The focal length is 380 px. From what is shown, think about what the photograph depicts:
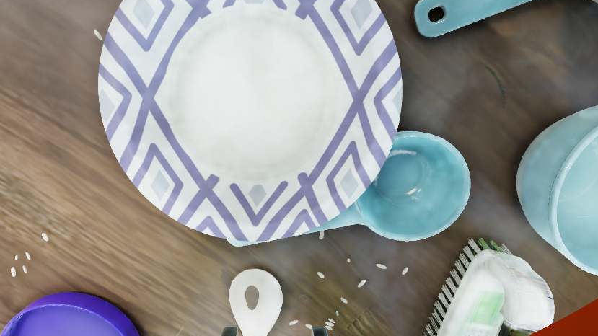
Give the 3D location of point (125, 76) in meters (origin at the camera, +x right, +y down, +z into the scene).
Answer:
(-0.086, -0.045, 0.183)

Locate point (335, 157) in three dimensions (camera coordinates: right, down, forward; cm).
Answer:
(2.1, -0.6, 21.7)

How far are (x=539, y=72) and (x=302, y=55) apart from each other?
0.14 meters

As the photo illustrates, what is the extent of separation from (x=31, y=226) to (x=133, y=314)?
0.09m

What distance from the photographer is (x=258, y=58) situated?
215mm

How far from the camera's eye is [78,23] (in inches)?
8.03

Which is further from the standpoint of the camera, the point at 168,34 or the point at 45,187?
the point at 45,187

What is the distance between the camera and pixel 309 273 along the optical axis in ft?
0.83

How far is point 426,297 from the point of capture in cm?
26.5

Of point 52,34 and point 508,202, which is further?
point 508,202

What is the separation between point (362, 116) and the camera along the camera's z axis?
205mm

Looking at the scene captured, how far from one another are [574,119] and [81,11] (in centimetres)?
26.9

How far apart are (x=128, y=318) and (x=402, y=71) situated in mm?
240

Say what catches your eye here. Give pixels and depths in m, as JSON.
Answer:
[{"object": "patterned plate", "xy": [300, 115], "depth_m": 0.225}, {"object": "off-white spoon", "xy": [249, 321], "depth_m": 0.259}, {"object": "brush", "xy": [518, 305], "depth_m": 0.202}]

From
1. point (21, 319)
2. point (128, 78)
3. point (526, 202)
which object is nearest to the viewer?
point (128, 78)

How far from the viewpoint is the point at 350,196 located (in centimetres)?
20.4

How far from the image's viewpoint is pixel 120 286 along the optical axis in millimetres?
246

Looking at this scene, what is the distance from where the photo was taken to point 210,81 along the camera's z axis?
216 millimetres
